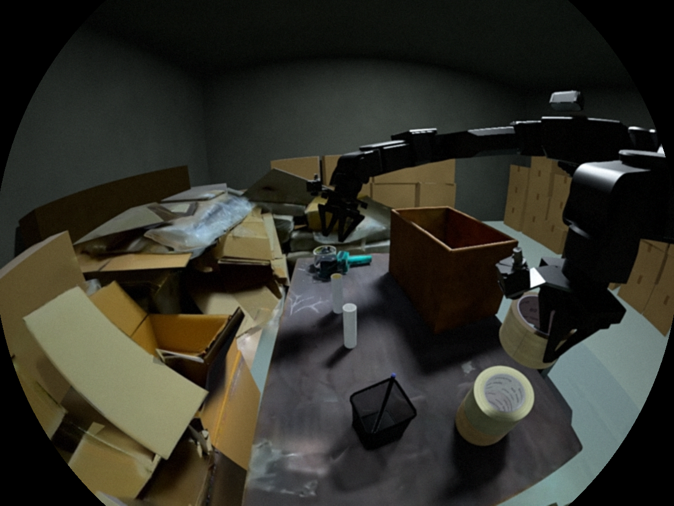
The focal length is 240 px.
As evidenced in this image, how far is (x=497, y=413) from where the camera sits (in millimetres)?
228

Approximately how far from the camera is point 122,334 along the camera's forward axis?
1.108ft

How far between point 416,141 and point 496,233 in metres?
0.335

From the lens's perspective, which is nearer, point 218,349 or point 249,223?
point 218,349

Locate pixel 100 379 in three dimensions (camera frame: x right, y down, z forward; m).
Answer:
(-0.424, 0.226, 0.224)

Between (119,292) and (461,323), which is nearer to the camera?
(461,323)

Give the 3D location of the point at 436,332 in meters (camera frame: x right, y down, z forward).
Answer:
(0.246, 0.195, 0.524)

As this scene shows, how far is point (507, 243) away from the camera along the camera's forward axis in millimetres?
459

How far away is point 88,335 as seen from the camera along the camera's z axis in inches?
10.48

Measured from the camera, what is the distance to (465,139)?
1.924ft

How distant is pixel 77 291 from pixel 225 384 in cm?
63.4

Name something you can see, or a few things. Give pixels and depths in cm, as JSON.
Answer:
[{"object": "brown box", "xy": [422, 264], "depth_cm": 56.5}, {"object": "tape roll", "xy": [479, 412], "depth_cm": 24.5}]

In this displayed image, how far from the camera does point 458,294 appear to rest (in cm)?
48.6

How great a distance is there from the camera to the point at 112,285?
0.682 m

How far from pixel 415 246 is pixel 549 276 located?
453 millimetres

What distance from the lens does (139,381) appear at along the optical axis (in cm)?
28.4

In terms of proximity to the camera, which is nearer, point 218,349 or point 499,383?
point 499,383

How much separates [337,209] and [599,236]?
0.528 metres
